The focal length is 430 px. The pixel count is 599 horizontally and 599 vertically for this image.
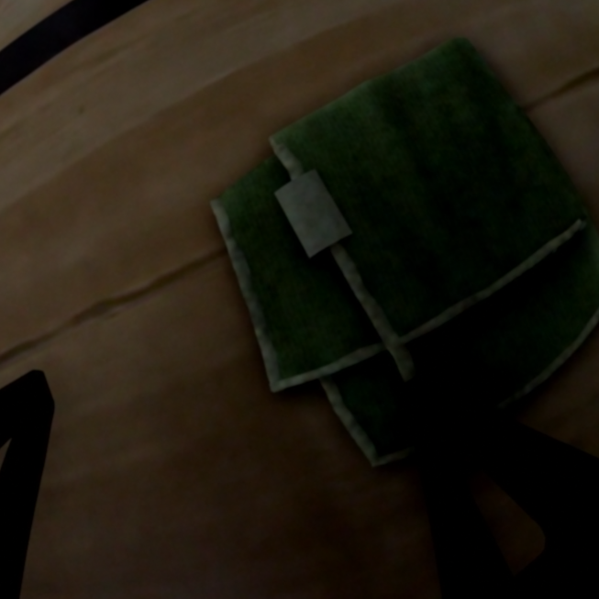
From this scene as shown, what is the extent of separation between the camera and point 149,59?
154mm

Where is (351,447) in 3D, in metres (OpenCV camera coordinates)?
(0.017, 0.045, 0.126)

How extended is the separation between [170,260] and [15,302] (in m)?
0.072

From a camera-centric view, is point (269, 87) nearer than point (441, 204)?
No

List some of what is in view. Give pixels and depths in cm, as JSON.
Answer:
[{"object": "green cloth", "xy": [398, 271], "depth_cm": 12.1}]

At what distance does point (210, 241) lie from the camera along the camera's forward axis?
0.458ft

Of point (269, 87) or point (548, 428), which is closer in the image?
point (548, 428)

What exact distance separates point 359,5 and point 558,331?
14.1 cm

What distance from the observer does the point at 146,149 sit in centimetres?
14.8

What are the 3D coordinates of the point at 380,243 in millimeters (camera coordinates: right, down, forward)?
(23, -16, 123)

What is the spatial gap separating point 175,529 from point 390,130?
0.147 metres

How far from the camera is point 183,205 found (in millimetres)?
143

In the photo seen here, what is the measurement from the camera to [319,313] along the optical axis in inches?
4.99

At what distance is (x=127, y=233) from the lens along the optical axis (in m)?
0.144

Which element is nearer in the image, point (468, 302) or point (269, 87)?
point (468, 302)

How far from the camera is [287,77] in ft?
0.474

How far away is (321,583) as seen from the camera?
0.121 metres

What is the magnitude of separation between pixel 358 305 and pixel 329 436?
1.59 inches
